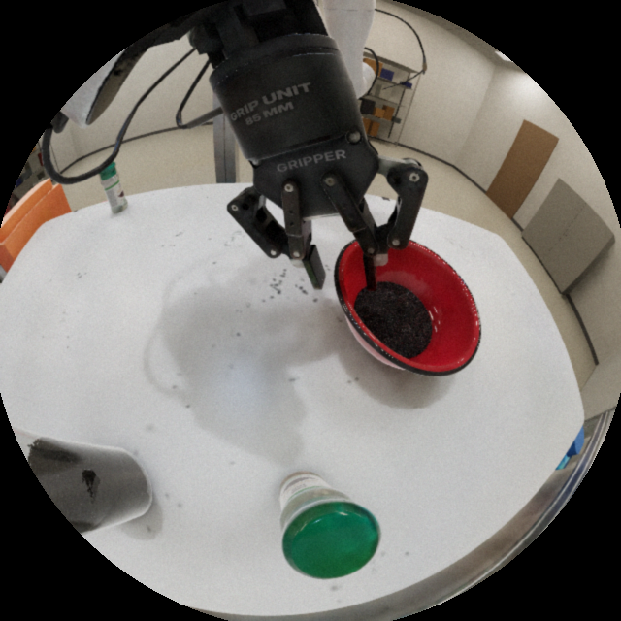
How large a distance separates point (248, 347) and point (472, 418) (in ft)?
0.811

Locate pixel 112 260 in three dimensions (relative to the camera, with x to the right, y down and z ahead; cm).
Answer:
(-28.2, -7.1, 21.9)

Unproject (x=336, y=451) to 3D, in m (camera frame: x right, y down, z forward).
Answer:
(0.021, 0.113, 0.151)

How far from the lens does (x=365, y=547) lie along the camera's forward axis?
0.148 feet

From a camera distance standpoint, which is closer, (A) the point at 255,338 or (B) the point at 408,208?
(B) the point at 408,208

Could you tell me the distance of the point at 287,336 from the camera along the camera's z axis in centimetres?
20.3

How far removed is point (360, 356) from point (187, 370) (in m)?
0.159

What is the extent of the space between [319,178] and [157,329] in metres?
0.197

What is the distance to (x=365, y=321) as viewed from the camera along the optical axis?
21.4 cm

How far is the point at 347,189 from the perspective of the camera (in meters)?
0.116

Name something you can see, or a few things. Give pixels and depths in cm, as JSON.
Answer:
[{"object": "green capped spice bottle", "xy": [118, 203], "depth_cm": 26.7}, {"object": "red bowl", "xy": [457, 336], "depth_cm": 18.9}]

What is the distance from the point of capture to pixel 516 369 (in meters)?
0.221

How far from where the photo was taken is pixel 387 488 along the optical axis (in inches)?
5.33

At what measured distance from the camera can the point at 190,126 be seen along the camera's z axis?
0.105 metres

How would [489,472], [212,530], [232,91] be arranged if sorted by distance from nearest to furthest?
[232,91] → [212,530] → [489,472]

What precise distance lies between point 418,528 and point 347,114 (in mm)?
302

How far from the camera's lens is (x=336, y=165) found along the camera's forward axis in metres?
0.107
